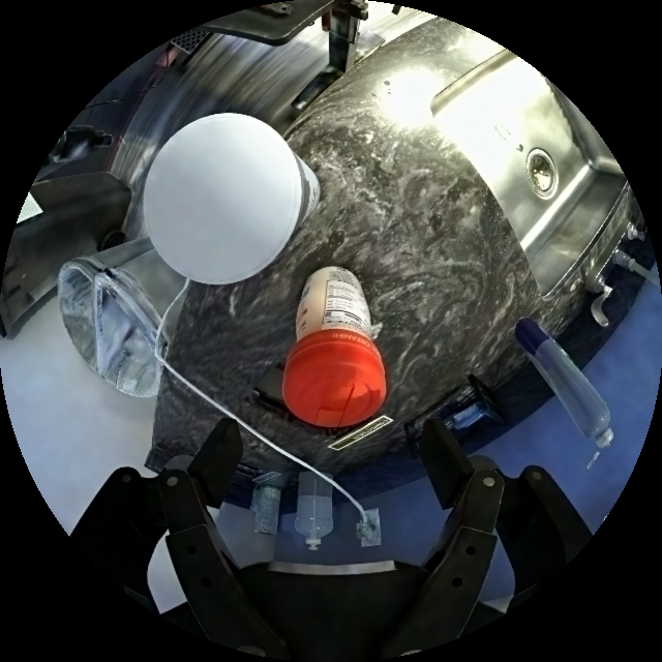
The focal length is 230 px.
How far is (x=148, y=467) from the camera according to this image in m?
0.561

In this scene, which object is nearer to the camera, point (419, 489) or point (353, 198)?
point (353, 198)

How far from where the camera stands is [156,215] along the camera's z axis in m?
0.073

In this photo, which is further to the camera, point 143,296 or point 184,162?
point 143,296

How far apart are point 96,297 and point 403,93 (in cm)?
79.1

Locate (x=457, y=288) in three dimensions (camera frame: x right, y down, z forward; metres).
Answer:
(0.178, -0.060, 0.285)

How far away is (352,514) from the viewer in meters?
0.534

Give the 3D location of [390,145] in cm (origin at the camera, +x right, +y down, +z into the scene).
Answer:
(6.5, -20.2, 18.6)

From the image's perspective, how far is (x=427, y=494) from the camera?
16.32 inches

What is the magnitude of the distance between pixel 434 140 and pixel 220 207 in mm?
254

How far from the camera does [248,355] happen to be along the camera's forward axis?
35.4 cm

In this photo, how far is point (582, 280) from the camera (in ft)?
0.837

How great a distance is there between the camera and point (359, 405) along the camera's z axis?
5.93 inches

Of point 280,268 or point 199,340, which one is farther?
point 199,340

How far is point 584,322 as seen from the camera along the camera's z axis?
10.94 inches

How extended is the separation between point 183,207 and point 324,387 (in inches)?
4.90

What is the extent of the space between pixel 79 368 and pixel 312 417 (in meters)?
1.136
